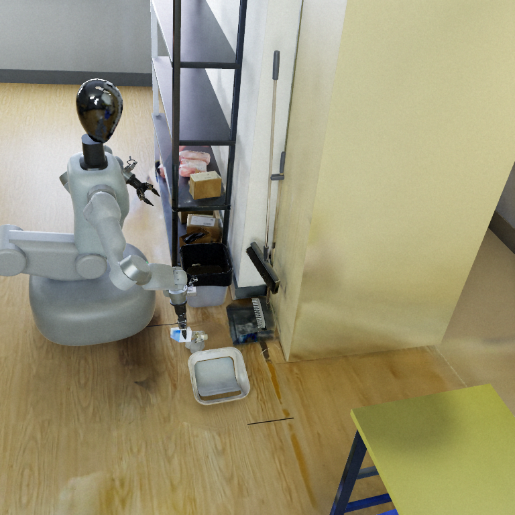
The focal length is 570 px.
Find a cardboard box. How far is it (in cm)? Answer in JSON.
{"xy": [209, 187], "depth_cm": 285.5}
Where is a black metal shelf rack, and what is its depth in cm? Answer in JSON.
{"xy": [191, 53], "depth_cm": 244.3}
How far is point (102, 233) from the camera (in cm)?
209.5
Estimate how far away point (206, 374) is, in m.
2.55
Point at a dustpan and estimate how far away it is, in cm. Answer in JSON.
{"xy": [253, 312], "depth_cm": 291.6}
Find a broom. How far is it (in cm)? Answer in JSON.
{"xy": [272, 284], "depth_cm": 258.2}
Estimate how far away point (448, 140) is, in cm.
207.2
